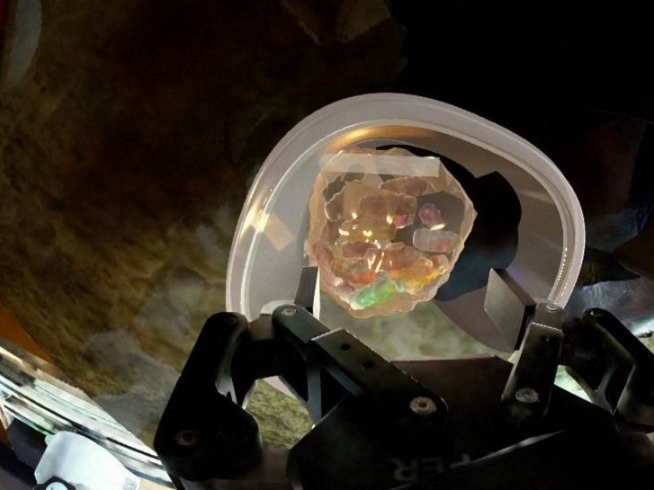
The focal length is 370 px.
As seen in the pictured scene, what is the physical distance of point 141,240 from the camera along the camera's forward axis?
24.8 centimetres

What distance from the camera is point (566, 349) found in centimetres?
11.3

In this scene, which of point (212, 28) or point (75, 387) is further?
point (75, 387)

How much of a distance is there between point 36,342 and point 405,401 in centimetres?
39.6

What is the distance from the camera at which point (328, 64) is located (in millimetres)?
201

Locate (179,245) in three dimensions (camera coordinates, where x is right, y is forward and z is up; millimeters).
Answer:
(-105, 248, 0)

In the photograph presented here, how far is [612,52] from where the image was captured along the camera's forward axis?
0.363 ft

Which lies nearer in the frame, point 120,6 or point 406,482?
point 406,482

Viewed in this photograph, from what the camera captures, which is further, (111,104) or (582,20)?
(111,104)

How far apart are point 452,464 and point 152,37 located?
0.261 m

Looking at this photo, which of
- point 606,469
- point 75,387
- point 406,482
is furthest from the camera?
point 75,387

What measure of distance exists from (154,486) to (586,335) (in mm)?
781

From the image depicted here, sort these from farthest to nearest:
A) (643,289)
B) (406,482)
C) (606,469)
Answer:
(643,289) → (406,482) → (606,469)

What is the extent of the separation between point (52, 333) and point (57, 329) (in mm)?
11

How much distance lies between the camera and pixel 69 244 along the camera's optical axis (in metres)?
0.251

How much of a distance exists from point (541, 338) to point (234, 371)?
0.095 m

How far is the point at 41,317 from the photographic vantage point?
28.1cm

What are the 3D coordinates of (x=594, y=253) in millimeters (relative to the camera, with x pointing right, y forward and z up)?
(155, 175, -5)

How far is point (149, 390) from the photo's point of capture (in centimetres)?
30.6

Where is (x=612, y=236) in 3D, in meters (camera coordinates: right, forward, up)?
(0.157, 0.161, 0.005)

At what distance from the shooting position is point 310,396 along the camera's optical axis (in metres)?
0.103

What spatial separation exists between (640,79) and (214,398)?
0.191 meters

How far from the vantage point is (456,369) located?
91 millimetres
